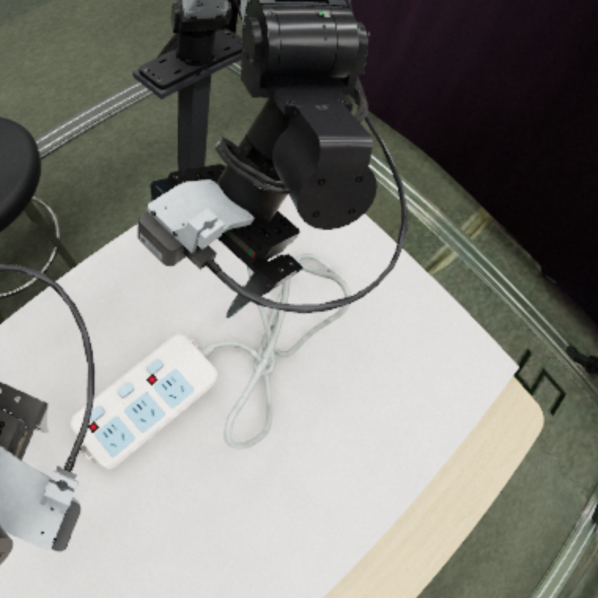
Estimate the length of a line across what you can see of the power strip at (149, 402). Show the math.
True span ≈ 7.2 cm
Edges: (125, 373), (166, 423)
Span in the image = √((166 − 125)² + (423 − 373)²) = 65 px
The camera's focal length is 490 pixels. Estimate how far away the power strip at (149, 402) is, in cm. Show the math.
Distance from the camera = focal length × true span / span in the image = 490 × 7.2 / 65 = 54.3 cm
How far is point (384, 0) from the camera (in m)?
1.248
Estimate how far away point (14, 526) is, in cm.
31.5
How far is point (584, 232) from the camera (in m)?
1.214
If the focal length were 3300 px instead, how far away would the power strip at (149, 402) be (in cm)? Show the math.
Distance from the camera = focal length × true span / span in the image = 3300 × 7.2 / 65 = 365.5 cm
